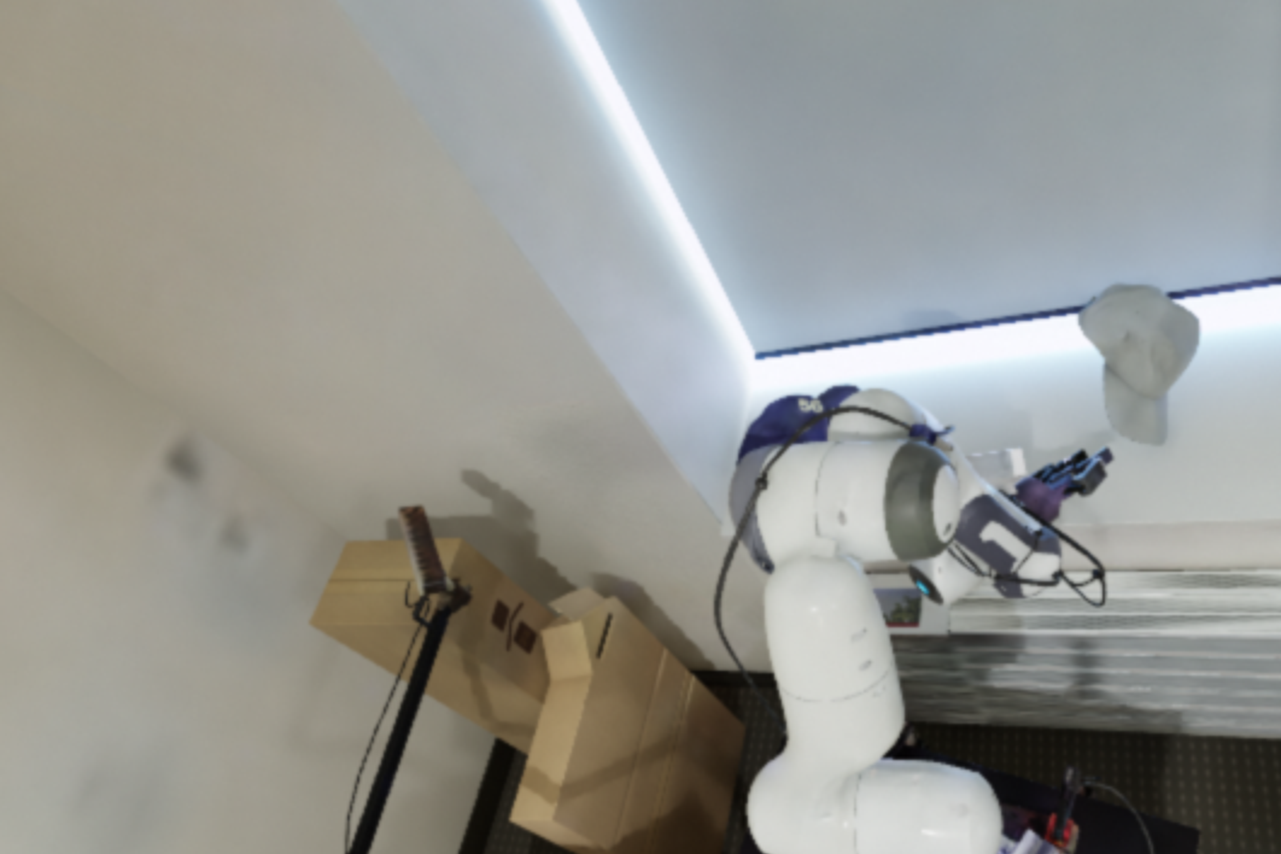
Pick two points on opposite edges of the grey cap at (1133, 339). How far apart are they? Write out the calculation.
Actual size ≈ 20.8 cm
Edges: (1107, 419), (1152, 286)
Size in pixels = √((1152 − 1107)² + (419 − 286)²) = 140 px
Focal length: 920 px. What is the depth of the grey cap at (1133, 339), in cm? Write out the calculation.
Distance from the camera = focal length × actual size ÷ size in pixels = 920 × 20.8 ÷ 140 = 136.7 cm
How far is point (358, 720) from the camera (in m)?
2.01
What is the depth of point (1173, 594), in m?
1.50
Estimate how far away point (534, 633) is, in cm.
173.1
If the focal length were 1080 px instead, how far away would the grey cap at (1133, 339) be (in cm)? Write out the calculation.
Distance from the camera = focal length × actual size ÷ size in pixels = 1080 × 20.8 ÷ 140 = 160.5 cm
